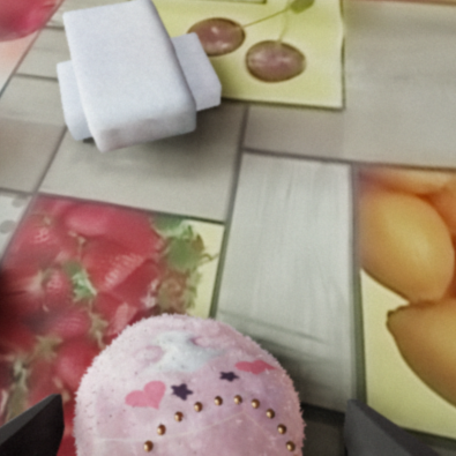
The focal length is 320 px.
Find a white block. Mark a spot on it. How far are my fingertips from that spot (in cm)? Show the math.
Where the fingertips would meet: pixel (201, 413), depth ≈ 9.9 cm
White block: pixel (142, 80), depth ≈ 15.7 cm
Ahead = object depth - fingertip depth = 15.7 - 9.9 = 5.8 cm
Right of the fingertips ≈ -2.7 cm
Down from the fingertips ≈ -12.5 cm
Distance = sqrt(ahead^2 + right^2 + down^2) = sqrt(5.8^2 + (-2.7)^2 + (-12.5)^2) = 14.0 cm
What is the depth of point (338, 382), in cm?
12.4
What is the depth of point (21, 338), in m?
0.141
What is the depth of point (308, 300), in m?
0.140
